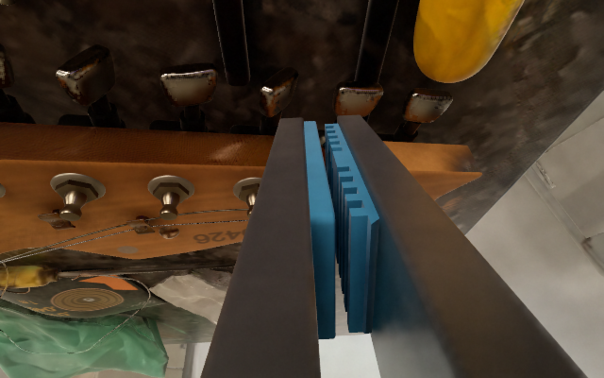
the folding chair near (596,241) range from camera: 0.636 m
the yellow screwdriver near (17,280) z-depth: 0.245 m
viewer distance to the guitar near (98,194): 0.100 m
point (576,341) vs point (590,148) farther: point (590,148)
